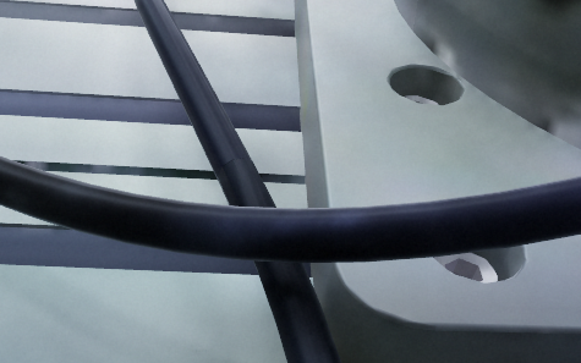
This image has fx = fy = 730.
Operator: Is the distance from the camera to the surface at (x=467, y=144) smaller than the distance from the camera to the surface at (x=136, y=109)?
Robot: yes
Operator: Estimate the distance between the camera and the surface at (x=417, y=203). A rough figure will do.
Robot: approx. 0.08 meters
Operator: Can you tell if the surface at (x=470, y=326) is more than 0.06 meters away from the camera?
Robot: yes
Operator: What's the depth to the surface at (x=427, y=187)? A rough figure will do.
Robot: approx. 0.11 meters
